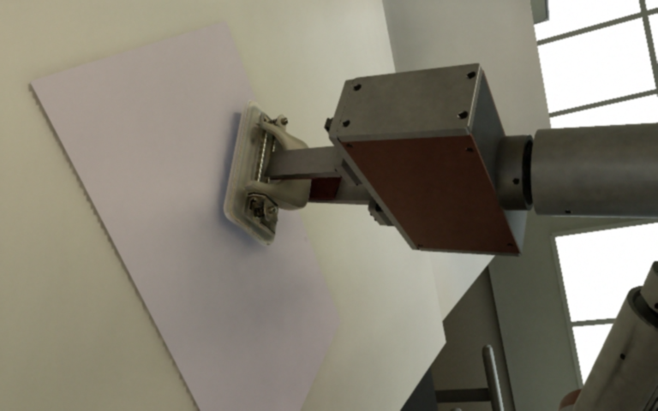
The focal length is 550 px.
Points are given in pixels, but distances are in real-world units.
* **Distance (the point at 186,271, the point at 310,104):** 0.29 meters
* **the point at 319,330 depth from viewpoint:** 0.50 meters
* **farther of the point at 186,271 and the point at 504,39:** The point at 504,39
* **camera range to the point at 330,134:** 0.32 meters
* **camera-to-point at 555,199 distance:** 0.31 meters
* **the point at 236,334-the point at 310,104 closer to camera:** The point at 236,334
